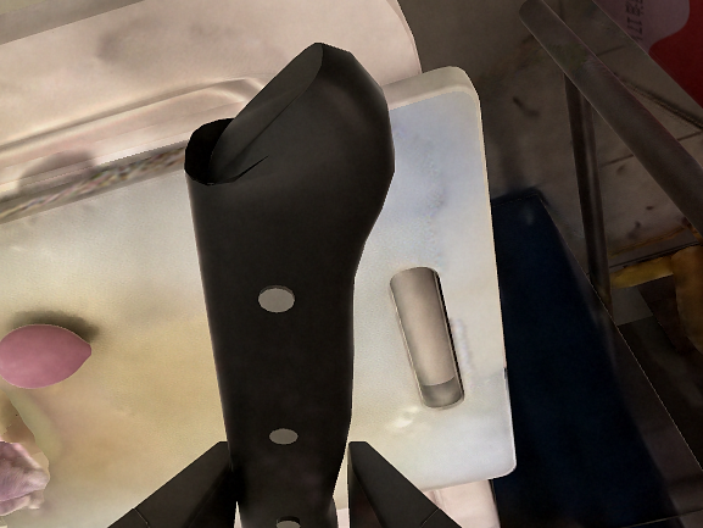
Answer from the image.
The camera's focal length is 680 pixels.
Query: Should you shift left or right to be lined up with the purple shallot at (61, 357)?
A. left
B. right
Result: A. left
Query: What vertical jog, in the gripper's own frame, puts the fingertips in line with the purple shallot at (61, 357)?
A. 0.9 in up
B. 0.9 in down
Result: B. 0.9 in down
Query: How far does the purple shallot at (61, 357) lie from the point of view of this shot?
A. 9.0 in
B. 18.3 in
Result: A. 9.0 in
